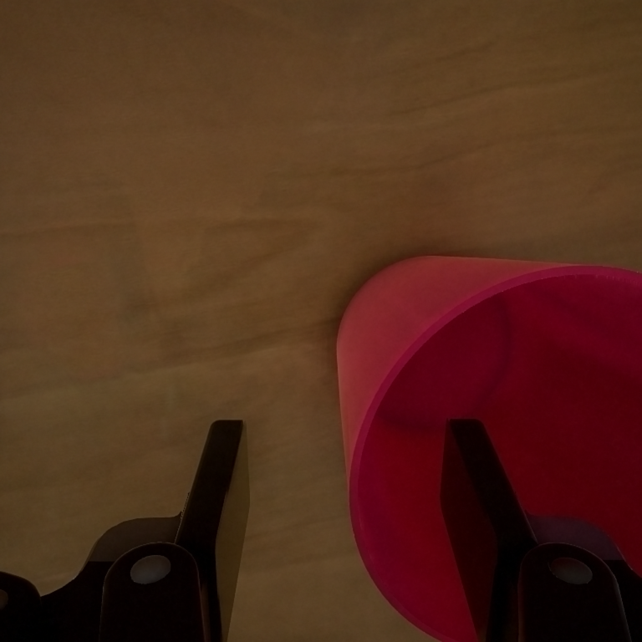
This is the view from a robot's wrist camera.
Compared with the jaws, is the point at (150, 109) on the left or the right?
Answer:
left
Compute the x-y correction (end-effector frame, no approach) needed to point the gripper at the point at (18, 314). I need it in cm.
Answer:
9.1 cm to the left / 1.0 cm up
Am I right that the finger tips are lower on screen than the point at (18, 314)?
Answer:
yes
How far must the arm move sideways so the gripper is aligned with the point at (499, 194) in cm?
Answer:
4.9 cm to the right
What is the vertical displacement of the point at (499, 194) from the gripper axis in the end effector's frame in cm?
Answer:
4.1 cm up
